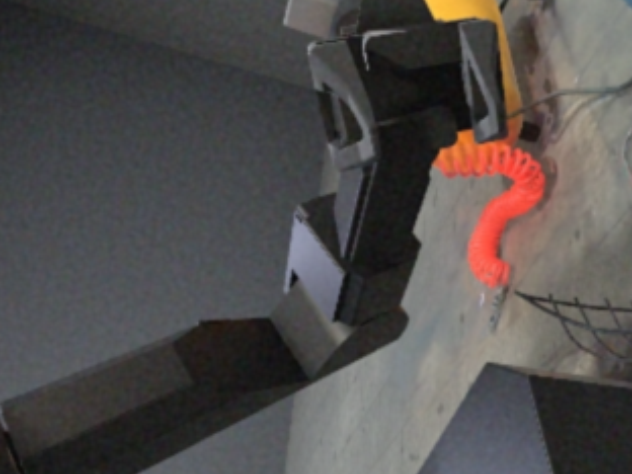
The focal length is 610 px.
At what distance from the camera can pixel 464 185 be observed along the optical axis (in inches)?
57.28

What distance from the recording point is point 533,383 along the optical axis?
478 millimetres

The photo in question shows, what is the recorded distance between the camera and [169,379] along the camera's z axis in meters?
0.560

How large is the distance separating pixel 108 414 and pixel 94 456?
0.031 meters

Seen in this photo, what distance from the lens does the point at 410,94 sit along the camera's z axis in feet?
1.171

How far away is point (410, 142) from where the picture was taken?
0.347 meters

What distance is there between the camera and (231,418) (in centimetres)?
60.0

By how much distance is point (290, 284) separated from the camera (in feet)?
2.174

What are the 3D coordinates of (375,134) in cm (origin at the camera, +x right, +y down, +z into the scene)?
(2.8, -4.5, 26.9)

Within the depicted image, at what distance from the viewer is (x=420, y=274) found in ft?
5.477

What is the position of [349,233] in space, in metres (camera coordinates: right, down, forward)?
(0.032, -0.004, 0.525)
